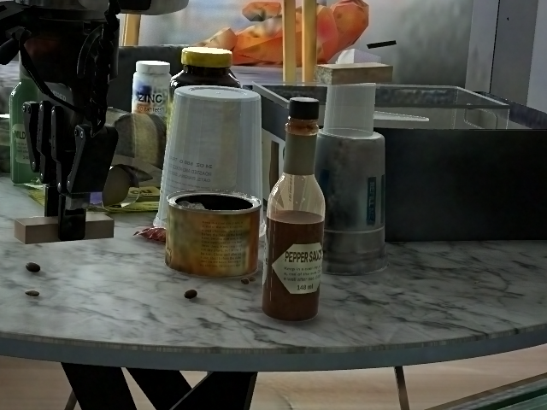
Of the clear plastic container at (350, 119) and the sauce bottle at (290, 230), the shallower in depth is the sauce bottle.
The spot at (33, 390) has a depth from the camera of 2.90 metres.
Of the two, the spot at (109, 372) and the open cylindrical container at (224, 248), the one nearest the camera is the open cylindrical container at (224, 248).
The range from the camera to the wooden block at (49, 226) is 1.05 metres.
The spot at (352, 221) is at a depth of 1.21 metres.
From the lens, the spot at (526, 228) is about 1.39 metres away.
